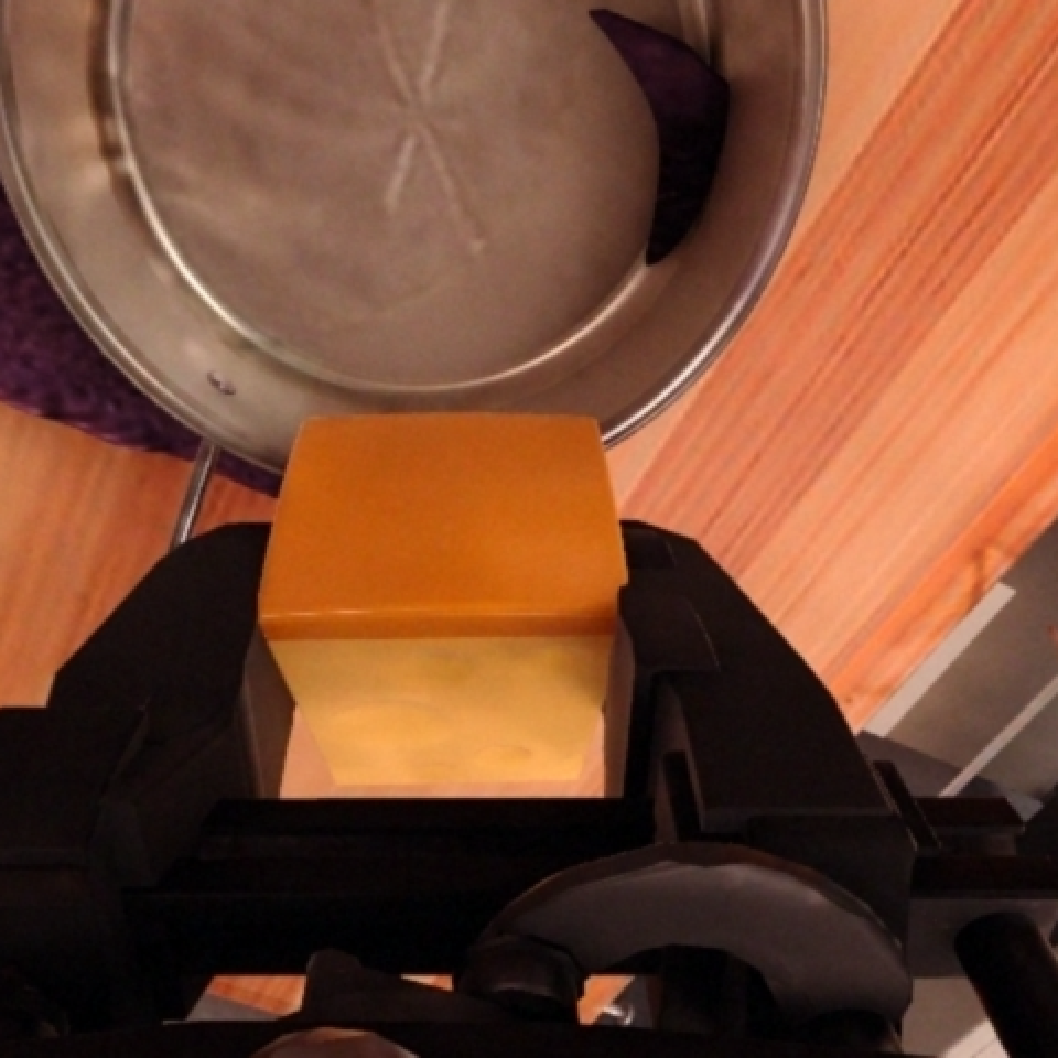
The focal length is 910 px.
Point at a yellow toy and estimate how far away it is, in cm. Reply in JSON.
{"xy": [378, 558], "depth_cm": 9.4}
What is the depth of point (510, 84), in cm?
13.3
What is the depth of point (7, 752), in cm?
6.9
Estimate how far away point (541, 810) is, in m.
0.076
